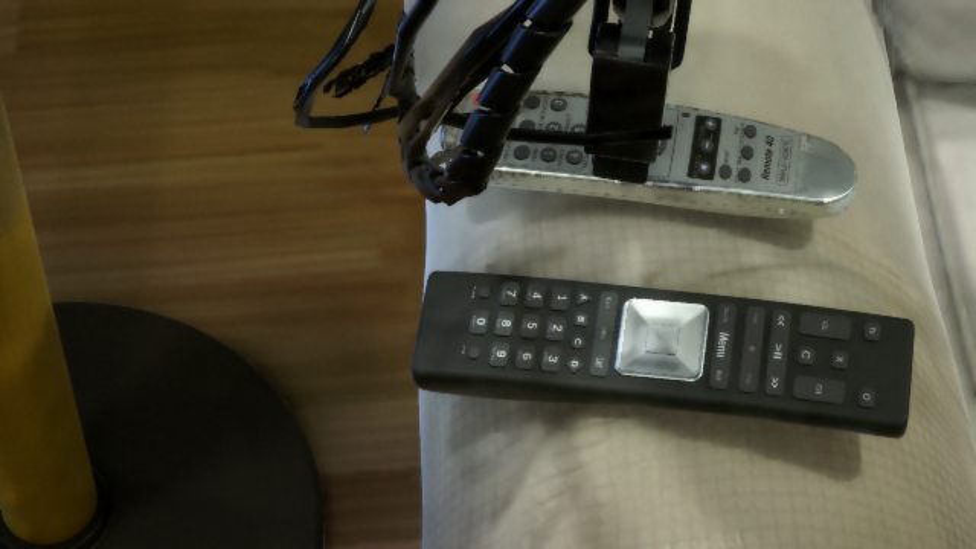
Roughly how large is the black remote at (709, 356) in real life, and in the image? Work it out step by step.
True size ≈ 18.5 cm
Endpoints: (418, 328), (911, 376)
Size in pixels = √((911 - 418)² + (376 - 328)²) = 495 px
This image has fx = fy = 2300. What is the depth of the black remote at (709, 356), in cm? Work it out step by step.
Distance from the camera = focal length × true size / size in pixels = 2300 × 18.5 / 495 = 86.0 cm
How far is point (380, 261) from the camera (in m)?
1.712
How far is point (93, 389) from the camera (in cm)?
160.1
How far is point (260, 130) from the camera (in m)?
1.778
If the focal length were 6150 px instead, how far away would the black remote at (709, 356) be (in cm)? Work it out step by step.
Distance from the camera = focal length × true size / size in pixels = 6150 × 18.5 / 495 = 229.8 cm
